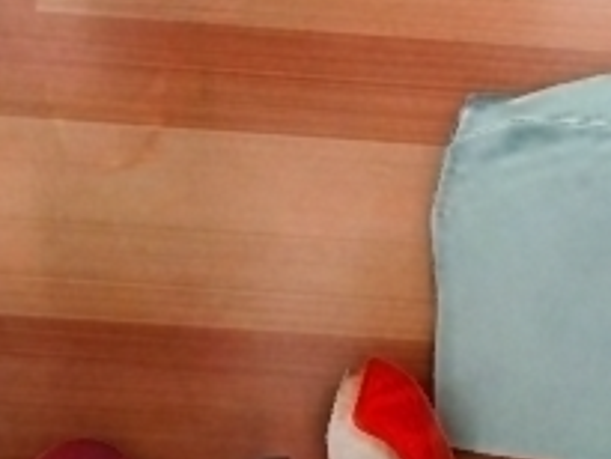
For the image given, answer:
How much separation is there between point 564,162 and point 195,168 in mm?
106

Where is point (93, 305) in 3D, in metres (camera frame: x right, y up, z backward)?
(-0.057, -0.018, -0.182)

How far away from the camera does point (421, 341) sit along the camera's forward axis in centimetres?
16.3

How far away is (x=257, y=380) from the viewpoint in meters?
0.177

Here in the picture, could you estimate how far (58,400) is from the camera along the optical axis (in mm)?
193

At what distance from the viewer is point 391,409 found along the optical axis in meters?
0.146

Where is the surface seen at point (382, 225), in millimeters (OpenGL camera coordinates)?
(24, 2, -155)

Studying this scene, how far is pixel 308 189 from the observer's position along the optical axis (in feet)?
0.517

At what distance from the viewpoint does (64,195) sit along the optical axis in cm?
17.5

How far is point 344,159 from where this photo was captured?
15.3cm

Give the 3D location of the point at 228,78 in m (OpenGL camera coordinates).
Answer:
(-0.020, 0.044, -0.154)

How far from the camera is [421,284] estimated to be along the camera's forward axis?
15.8 cm

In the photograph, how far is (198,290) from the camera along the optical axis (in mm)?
174
